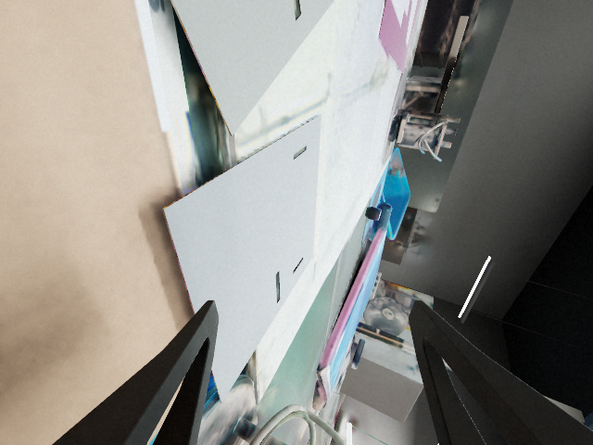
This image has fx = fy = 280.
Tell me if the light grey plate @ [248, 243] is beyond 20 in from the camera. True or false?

false

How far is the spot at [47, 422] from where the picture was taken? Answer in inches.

4.7 in

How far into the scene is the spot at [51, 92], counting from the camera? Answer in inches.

3.6 in

